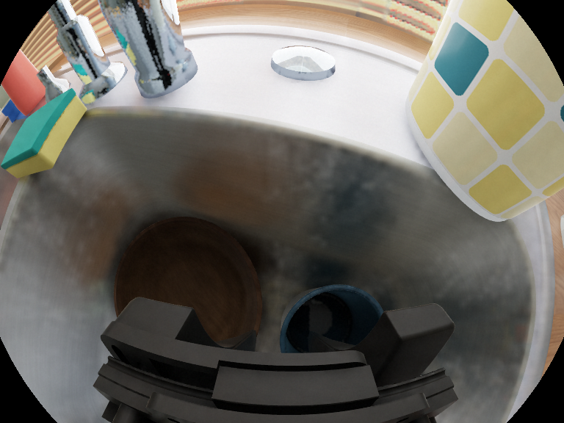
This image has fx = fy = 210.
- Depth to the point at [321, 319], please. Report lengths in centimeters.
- About 21.5 centimeters.
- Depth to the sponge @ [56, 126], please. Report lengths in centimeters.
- About 7.3 centimeters.
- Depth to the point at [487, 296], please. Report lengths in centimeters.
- About 8.7 centimeters.
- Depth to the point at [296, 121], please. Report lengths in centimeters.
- About 8.4 centimeters.
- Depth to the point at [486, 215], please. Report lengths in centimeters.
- About 6.3 centimeters.
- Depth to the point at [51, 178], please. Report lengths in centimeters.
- About 10.3 centimeters.
